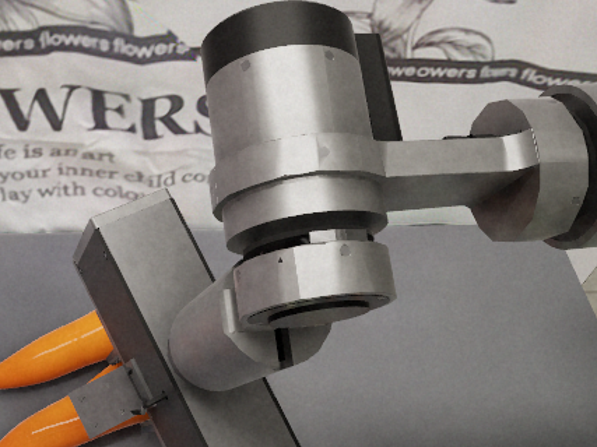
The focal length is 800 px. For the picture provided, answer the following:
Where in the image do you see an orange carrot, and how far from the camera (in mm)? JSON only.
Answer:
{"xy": [42, 365], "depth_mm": 541}

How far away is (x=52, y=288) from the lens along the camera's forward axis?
2.004 ft

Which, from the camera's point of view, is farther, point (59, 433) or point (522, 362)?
point (522, 362)

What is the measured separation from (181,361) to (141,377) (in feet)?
0.256

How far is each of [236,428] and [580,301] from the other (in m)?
0.429

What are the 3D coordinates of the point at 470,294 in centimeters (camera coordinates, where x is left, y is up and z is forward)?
(-14.5, -6.0, 68.6)

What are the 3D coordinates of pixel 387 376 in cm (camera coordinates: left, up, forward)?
(-6.8, -11.8, 61.7)

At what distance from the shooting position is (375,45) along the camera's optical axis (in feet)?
0.946

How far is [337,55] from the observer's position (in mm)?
260

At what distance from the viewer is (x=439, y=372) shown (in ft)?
2.063

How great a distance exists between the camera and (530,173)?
27.2 cm

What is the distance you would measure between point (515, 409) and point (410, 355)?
8.8 cm

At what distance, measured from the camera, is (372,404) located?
1.964ft

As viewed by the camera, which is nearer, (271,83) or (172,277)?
(271,83)

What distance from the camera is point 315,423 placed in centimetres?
57.9

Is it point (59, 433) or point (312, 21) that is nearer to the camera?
point (312, 21)

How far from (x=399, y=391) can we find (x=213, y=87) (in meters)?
0.400

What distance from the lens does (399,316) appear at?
65.7cm
